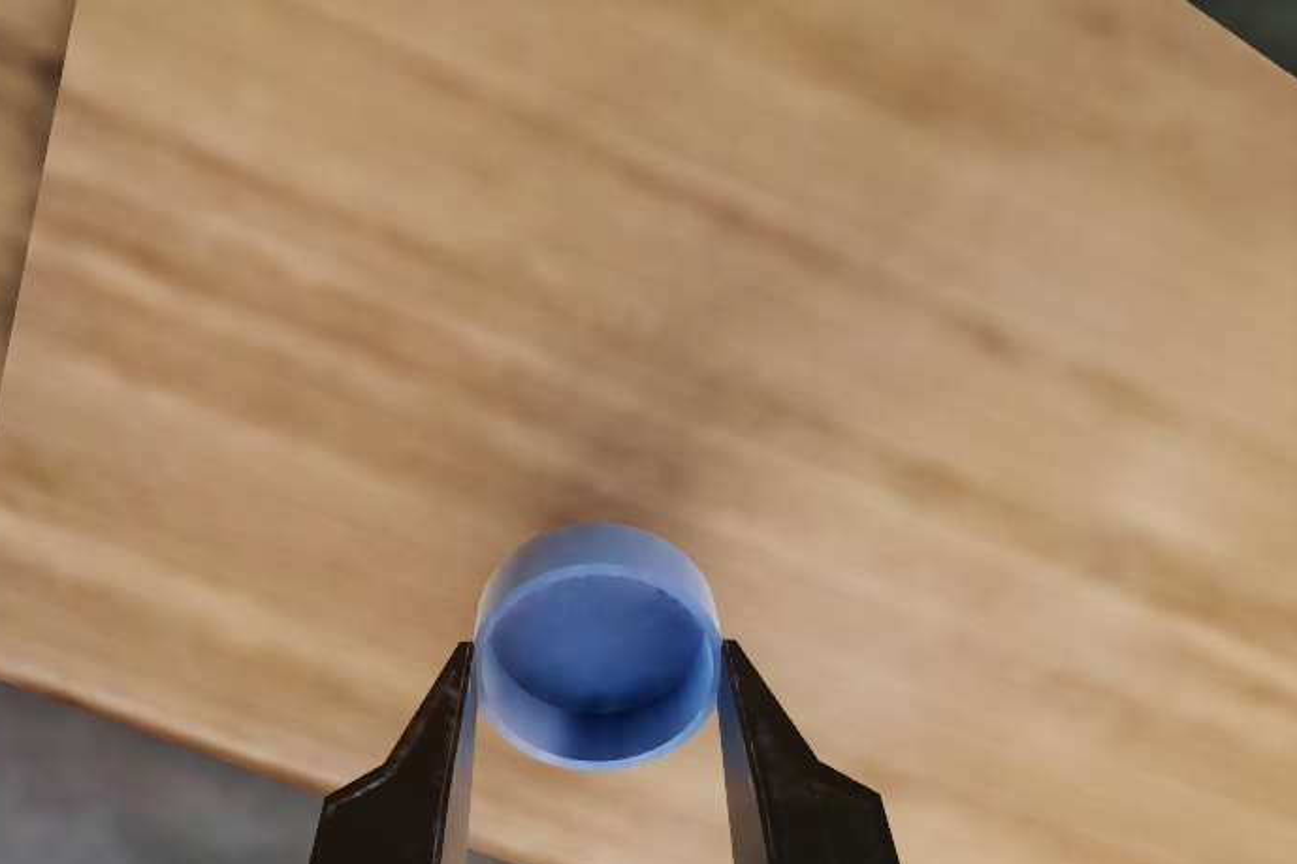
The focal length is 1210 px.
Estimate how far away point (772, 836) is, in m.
0.111
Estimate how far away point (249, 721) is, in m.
0.194
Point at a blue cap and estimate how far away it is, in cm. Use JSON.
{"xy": [573, 671], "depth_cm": 15.8}
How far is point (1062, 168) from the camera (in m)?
0.150
